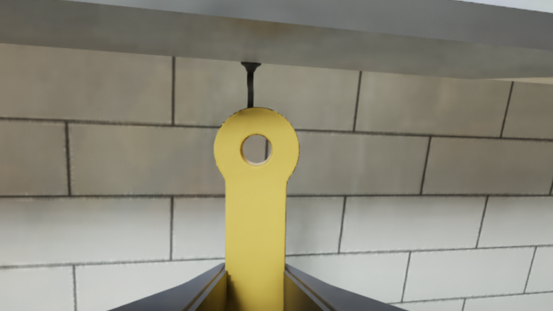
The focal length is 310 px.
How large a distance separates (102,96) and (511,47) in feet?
0.49

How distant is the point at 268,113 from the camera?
80 mm

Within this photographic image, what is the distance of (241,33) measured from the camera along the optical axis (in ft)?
0.22

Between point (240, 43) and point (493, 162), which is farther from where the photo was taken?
point (493, 162)

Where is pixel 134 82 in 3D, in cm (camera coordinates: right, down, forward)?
(-6.9, -3.5, 14.5)

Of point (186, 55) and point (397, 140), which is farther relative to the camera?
point (397, 140)

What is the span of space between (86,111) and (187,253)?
90mm

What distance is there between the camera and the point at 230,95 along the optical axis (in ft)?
0.52

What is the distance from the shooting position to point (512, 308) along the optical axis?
0.24 metres

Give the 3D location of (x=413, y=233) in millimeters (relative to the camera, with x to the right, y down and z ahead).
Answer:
(85, 49, 206)

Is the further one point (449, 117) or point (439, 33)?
point (449, 117)

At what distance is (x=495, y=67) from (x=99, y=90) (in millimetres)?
157

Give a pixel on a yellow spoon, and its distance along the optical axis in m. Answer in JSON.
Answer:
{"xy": [251, 211], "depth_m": 0.081}

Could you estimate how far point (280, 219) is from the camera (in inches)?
3.22

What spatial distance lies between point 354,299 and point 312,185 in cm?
13.0

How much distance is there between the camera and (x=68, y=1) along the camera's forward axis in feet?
0.15

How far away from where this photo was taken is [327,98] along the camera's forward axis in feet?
0.56

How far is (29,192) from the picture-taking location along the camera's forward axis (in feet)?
0.47
